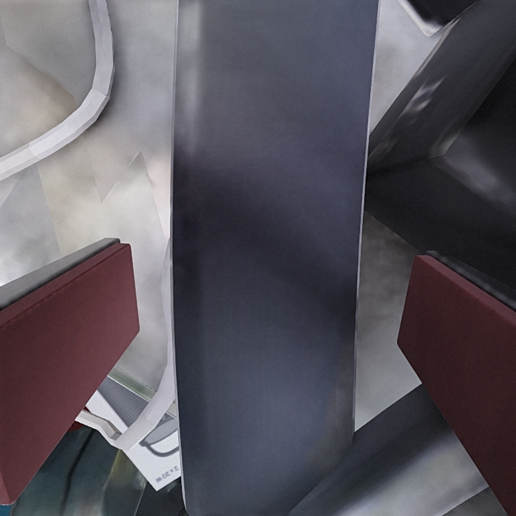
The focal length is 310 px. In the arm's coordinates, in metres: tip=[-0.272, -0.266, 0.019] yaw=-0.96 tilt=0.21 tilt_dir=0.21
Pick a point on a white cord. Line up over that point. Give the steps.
White cord: at (52, 142)
Spot straight below the gripper: (267, 290)
Offset right in the image ~ -0.083 m
Offset up in the image ~ 0.044 m
Image right, in the arm's axes = (cos(yaw), sin(yaw)) = (cos(-0.96), sin(-0.96)) = (0.574, -0.819)
Image up, in the arm's axes = (-sin(yaw), cos(yaw)) = (0.819, 0.574)
Move = offset right * image right + offset up * image up = -0.083 * (0.574, -0.819) + 0.044 * (0.819, 0.574) = (-0.012, 0.093) m
Target = tip + move = (-0.272, -0.266) + (-0.012, 0.093) = (-0.284, -0.173) m
Distance to move = sqrt((-0.012)**2 + 0.093**2) = 0.094 m
Lined up already (within 0.02 m)? 0.094 >= 0.02, so no
